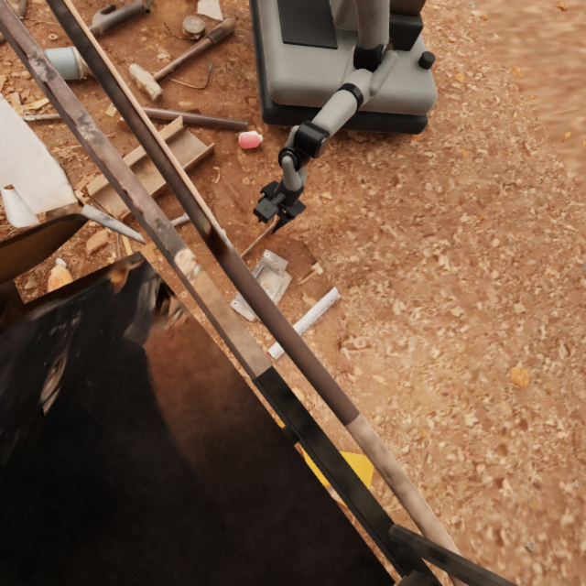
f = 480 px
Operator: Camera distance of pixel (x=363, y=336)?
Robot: roughly 1.208 metres
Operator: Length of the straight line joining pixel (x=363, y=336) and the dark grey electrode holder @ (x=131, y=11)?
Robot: roughly 1.121 metres
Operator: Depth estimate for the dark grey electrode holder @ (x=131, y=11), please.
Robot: roughly 1.366 metres
